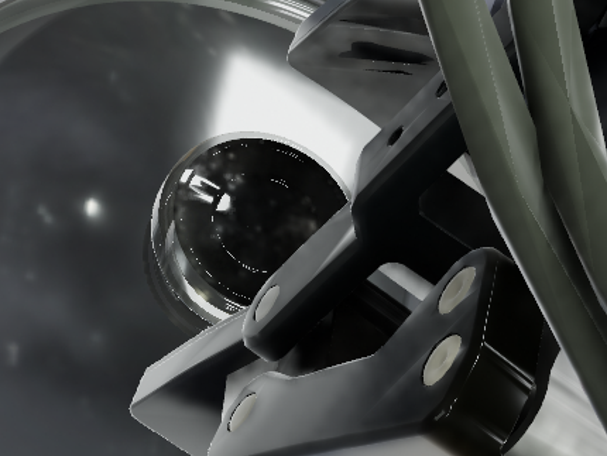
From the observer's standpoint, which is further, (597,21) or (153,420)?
(153,420)

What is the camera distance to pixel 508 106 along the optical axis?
0.191 m

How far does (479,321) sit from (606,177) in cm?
7.6

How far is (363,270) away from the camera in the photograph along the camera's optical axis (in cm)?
30.5

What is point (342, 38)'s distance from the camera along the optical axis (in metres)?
0.380

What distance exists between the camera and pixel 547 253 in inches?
7.29

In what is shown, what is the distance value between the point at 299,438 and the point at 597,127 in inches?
3.91

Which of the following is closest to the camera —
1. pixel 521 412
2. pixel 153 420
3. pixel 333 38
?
pixel 521 412

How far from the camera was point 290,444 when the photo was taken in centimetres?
28.3

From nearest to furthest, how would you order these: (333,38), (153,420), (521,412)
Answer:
(521,412), (153,420), (333,38)

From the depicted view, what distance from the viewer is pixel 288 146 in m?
0.381

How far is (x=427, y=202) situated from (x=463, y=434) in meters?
0.051

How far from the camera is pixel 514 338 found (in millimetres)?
260

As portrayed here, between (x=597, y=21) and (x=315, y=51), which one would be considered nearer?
(x=597, y=21)

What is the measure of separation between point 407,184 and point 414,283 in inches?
0.77

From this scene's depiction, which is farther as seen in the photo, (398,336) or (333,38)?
(333,38)

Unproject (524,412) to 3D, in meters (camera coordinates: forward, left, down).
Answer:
(0.267, -0.023, 0.019)

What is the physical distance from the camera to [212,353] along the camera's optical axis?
1.096ft

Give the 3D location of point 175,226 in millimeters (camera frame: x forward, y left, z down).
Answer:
(369, 18, 0)

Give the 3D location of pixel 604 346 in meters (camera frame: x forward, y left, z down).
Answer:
(0.182, -0.021, 0.008)

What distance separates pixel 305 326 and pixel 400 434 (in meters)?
0.053

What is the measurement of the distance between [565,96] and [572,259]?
13 mm

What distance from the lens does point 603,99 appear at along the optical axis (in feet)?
0.892
